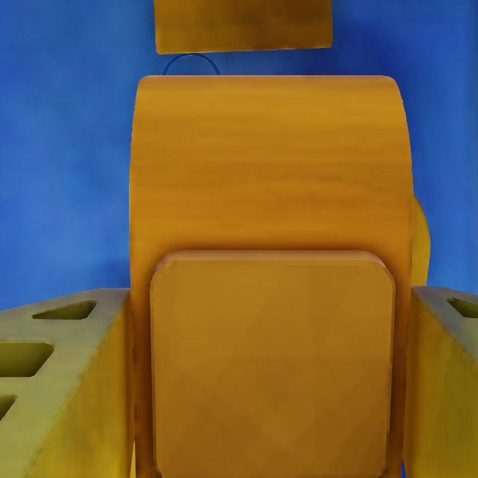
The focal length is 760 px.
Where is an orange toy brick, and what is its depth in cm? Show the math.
Position in the image: (308, 304)
Endpoints: (130, 276), (411, 276)
Span in pixels = 411 - 130 = 281 px
Real span ≈ 3.2 cm
Distance from the camera = focal length * real span / span in pixels = 760 * 3.2 / 281 = 8.7 cm
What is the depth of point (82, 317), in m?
0.087
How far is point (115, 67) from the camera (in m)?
0.162
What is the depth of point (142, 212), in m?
0.085
